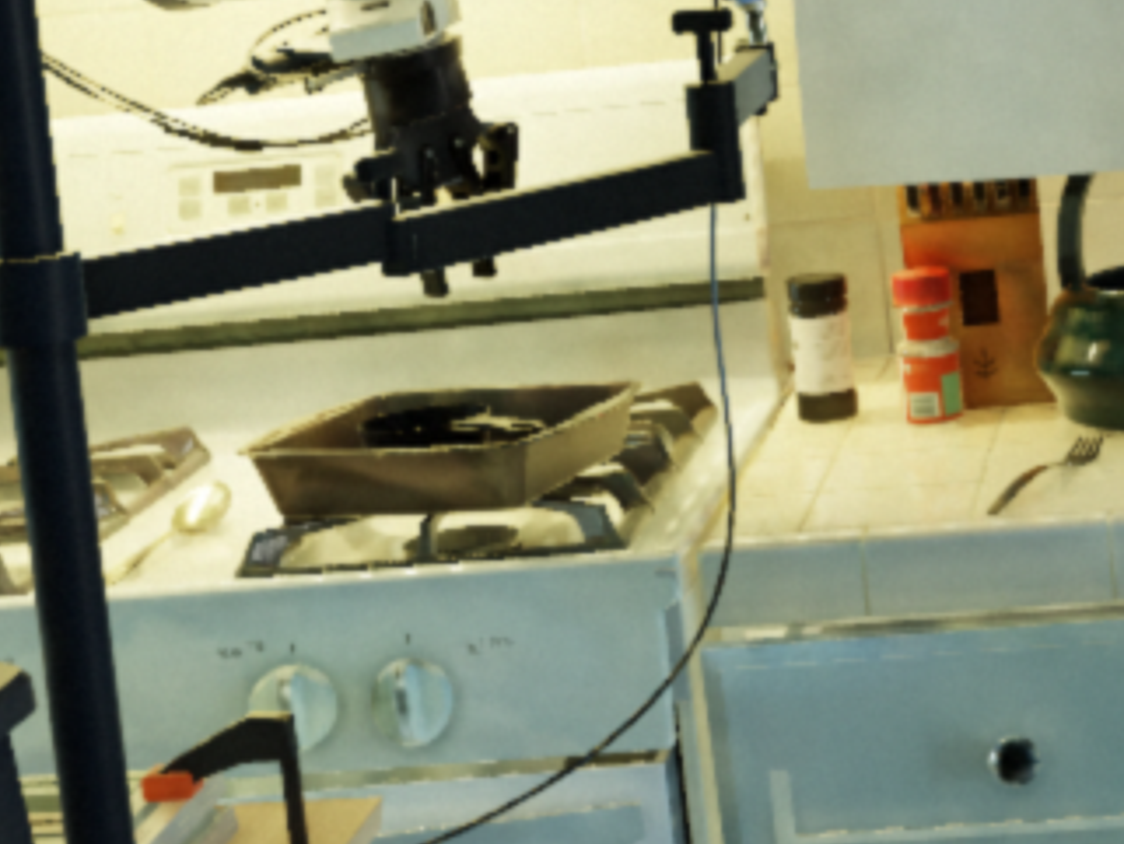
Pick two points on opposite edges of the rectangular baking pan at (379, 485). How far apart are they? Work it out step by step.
Actual span: about 25.4 cm
Edges: (252, 459), (623, 442)
Span in the image = sqrt((623 - 252)^2 + (459 - 442)^2) = 371 px
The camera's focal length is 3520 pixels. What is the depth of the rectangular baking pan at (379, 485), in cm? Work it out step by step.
Distance = focal length * actual span / span in the image = 3520 * 25.4 / 371 = 241.0 cm
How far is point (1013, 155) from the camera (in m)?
2.458
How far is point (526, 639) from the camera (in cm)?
220.6
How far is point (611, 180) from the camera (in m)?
1.849
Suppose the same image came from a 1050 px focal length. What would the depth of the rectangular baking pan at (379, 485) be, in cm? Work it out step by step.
Distance = focal length * actual span / span in the image = 1050 * 25.4 / 371 = 71.9 cm
